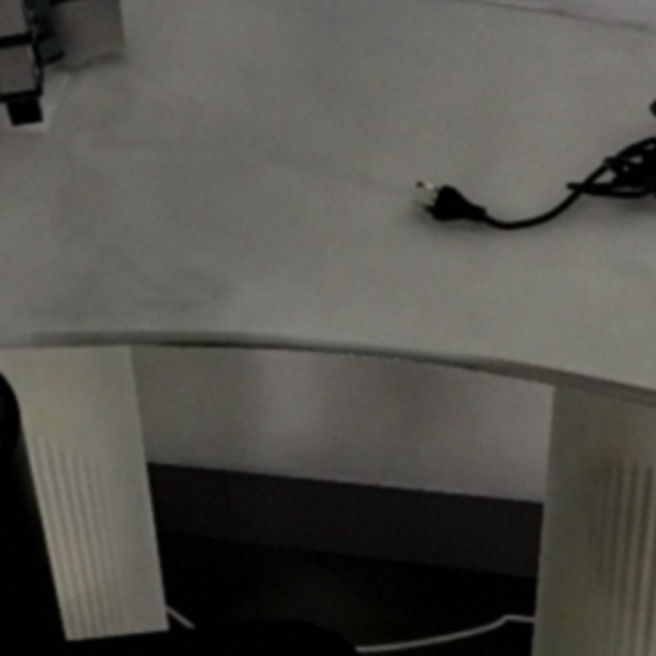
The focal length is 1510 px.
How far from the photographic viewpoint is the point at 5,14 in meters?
1.074

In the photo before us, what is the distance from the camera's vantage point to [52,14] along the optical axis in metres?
1.303

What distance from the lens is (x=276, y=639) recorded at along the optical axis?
1.296 m

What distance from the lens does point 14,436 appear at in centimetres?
70.7

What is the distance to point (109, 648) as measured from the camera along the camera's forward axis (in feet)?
4.237

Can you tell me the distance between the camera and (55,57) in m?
1.294
